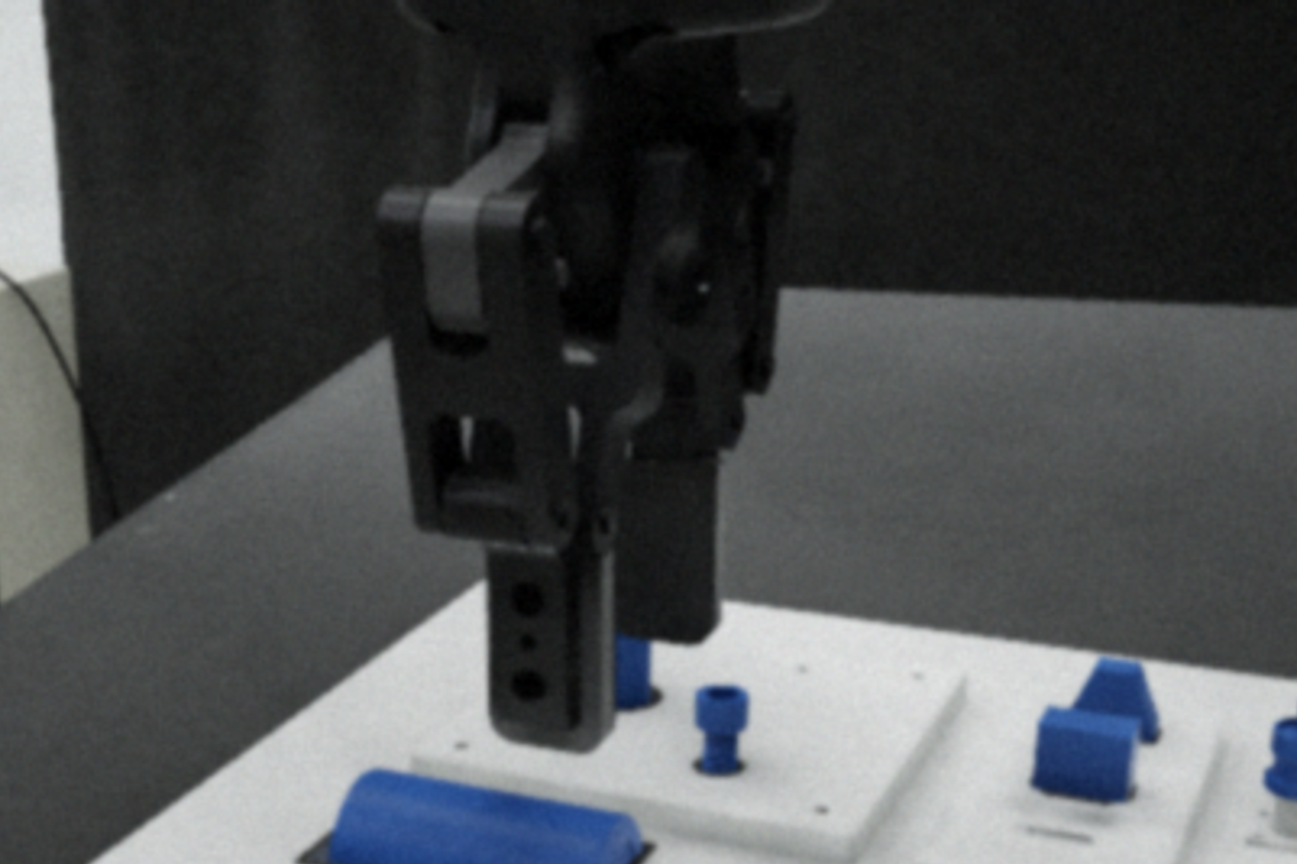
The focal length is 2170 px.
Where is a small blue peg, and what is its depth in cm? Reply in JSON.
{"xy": [716, 720], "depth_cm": 50.9}
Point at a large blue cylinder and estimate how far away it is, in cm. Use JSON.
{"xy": [412, 836], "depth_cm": 44.4}
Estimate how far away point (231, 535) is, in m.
0.747
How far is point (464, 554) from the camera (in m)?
0.722
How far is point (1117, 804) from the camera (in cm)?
49.5
